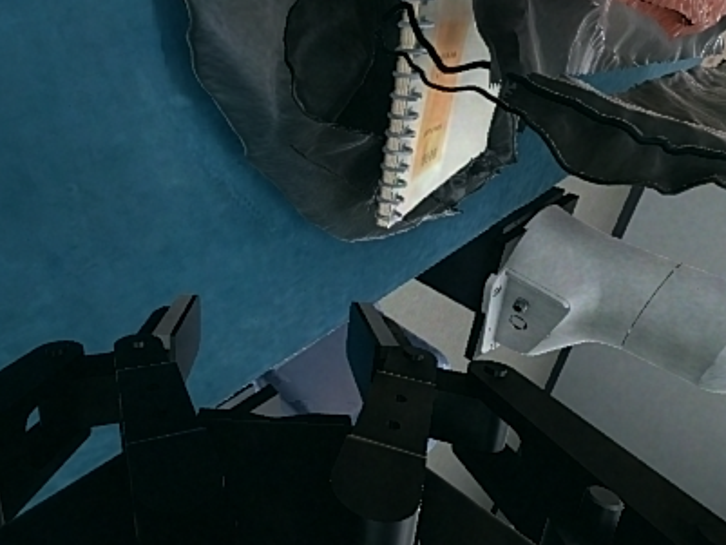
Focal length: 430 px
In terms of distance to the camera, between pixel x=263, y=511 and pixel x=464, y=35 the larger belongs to pixel x=464, y=35.
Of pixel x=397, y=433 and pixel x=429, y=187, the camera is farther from pixel x=429, y=187.
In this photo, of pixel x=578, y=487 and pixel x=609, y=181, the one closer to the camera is pixel x=578, y=487.
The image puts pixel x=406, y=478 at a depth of 0.062 meters.
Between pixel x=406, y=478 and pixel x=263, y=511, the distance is 0.021 meters.
